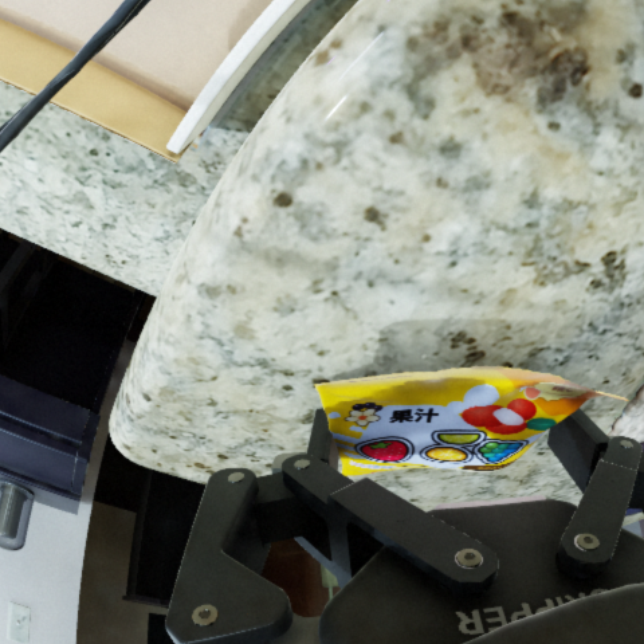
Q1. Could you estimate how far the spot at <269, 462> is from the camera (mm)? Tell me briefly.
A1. 195 millimetres or so.

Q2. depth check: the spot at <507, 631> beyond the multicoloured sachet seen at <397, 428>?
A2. nope

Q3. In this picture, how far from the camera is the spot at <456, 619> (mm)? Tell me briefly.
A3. Roughly 57 millimetres from the viewpoint.

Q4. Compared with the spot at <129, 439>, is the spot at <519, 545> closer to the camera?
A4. yep

